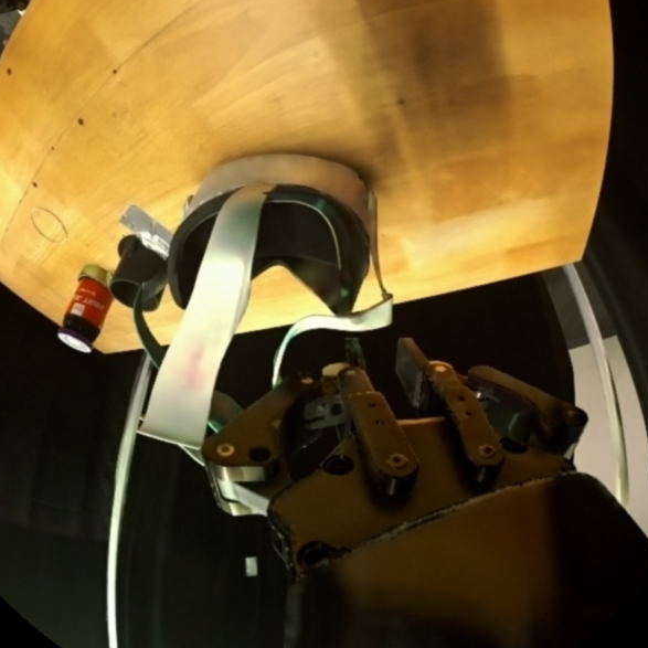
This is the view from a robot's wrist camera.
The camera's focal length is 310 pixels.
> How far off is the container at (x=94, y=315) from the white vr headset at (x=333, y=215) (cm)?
around 42.9 cm
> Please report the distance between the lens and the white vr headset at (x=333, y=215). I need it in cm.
around 18.9 cm
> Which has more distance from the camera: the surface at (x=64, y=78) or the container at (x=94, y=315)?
the container at (x=94, y=315)
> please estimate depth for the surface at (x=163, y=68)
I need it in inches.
around 6.6 in
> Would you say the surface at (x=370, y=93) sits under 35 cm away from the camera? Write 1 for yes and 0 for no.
1
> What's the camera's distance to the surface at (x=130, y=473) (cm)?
around 82.3 cm
